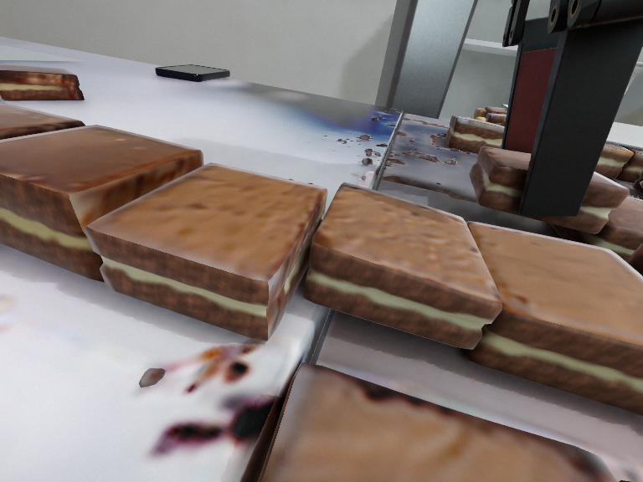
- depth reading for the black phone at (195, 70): 52 cm
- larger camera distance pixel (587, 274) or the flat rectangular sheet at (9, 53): the flat rectangular sheet at (9, 53)
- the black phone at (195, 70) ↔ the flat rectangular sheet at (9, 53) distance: 28 cm
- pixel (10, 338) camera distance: 7 cm
